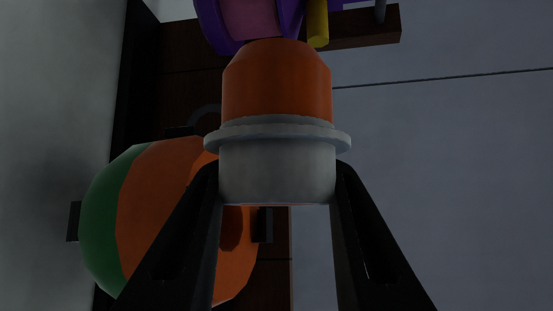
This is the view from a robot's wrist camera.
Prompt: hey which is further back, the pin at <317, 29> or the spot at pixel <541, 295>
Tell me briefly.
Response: The spot at pixel <541, 295>, it's more distant.

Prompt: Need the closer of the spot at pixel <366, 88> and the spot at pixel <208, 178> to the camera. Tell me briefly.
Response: The spot at pixel <208, 178> is closer.

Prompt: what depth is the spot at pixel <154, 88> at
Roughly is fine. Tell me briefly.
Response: Roughly 39 cm from the viewpoint.

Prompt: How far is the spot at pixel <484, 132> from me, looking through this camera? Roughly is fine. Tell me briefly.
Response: The spot at pixel <484, 132> sits about 51 cm away.

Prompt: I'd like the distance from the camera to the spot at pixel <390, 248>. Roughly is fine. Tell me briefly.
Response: The camera is 9 cm from the spot at pixel <390, 248>.

